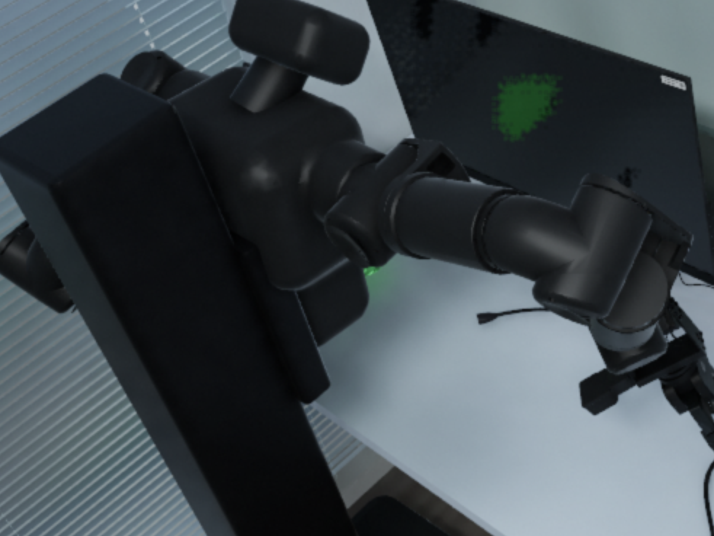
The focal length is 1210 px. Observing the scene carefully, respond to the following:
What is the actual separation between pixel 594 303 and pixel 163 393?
580 millimetres

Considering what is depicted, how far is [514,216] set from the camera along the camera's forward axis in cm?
112.1

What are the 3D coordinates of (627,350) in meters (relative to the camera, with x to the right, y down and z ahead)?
(0.299, 0.090, 1.314)

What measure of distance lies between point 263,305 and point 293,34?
1.051 ft

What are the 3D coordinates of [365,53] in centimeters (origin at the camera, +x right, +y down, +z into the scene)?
(1.1, -25.4, 145.5)

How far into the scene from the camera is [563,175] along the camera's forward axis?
6.000ft

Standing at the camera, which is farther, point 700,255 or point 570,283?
point 700,255

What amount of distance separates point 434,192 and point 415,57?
0.744 m

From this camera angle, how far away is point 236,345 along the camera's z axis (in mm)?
1487

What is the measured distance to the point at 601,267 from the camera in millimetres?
1091

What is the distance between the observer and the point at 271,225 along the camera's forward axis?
140.0cm

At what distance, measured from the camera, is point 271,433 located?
158.4cm

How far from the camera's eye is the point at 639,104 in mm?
1574

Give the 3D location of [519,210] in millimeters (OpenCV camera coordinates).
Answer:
(152, -54, 1122)

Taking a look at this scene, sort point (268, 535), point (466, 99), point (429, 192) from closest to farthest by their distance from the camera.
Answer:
point (429, 192)
point (268, 535)
point (466, 99)

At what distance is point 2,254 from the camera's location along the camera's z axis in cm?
168.4

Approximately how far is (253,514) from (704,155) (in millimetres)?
827

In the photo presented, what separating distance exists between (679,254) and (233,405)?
2.034ft

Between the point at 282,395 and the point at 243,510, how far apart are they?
0.546 ft

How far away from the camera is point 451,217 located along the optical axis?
3.891 ft

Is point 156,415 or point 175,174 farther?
point 156,415

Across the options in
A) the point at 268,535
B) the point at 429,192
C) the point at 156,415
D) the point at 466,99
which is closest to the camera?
the point at 429,192

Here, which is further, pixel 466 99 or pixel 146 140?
pixel 466 99
